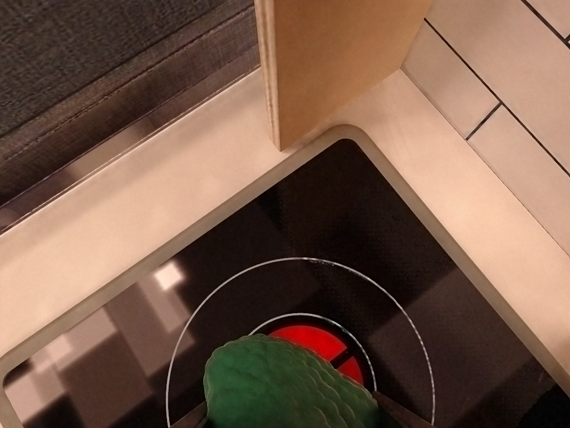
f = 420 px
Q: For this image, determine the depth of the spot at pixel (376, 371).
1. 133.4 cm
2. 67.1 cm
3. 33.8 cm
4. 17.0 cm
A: 4
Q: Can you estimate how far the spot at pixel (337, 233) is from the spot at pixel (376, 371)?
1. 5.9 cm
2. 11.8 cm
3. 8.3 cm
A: 1
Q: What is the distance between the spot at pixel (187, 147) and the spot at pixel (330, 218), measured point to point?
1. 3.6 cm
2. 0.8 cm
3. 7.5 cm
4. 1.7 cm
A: 3
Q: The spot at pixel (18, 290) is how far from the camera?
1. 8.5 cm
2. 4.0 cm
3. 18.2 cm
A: 3
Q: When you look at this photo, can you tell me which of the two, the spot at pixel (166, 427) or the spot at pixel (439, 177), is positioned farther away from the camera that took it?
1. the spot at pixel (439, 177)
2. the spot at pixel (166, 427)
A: 1
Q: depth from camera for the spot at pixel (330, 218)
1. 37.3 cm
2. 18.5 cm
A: 2
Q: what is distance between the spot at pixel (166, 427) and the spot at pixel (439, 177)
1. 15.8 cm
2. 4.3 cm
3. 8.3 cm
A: 1
